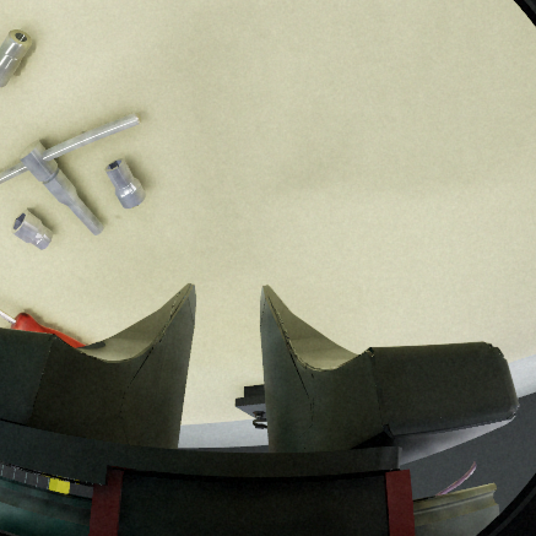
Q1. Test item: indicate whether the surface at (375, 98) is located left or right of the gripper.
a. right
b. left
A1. a

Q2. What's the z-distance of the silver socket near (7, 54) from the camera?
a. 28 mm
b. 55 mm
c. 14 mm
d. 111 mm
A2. d

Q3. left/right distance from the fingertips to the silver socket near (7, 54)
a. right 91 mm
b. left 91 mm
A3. b

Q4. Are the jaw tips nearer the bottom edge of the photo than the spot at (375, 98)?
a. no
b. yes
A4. b

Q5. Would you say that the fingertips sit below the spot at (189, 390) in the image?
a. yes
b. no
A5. b

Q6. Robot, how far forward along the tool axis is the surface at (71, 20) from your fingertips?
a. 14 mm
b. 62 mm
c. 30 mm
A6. b

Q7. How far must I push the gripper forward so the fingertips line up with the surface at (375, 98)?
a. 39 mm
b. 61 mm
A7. b

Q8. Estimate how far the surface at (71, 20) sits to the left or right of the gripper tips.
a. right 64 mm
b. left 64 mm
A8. b

